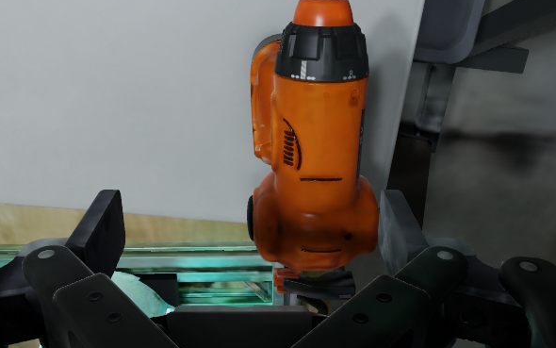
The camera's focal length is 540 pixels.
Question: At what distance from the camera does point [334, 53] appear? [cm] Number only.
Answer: 26.6

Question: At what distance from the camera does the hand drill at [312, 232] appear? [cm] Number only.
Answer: 29.7

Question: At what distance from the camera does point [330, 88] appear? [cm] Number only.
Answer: 27.0

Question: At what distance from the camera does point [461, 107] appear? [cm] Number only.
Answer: 145.7

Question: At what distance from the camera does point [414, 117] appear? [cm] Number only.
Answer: 146.2

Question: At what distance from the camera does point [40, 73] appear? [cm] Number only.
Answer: 50.7

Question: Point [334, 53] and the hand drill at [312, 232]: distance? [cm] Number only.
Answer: 9.7

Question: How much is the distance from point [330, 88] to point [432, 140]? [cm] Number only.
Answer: 122.0

